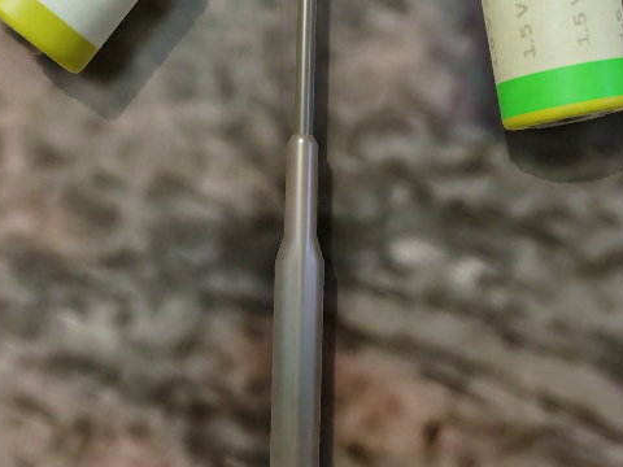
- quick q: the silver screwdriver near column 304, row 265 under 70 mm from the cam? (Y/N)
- N
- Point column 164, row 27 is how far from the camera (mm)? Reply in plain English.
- Measured from the camera, point column 164, row 27 is 106 mm away.
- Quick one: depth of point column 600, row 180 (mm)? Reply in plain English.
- Point column 600, row 180 has a depth from the camera of 108 mm.
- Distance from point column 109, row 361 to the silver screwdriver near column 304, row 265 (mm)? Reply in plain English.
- Straight-line distance, the silver screwdriver near column 304, row 265 to point column 109, row 361: 27 mm.
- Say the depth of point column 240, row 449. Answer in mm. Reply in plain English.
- Point column 240, row 449 has a depth from the camera of 108 mm.
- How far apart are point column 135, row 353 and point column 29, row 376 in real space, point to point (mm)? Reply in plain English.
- The direct distance between point column 135, row 353 and point column 29, row 376 works out to 13 mm.
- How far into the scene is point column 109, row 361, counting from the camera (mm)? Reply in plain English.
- Point column 109, row 361 appears at a camera distance of 107 mm.
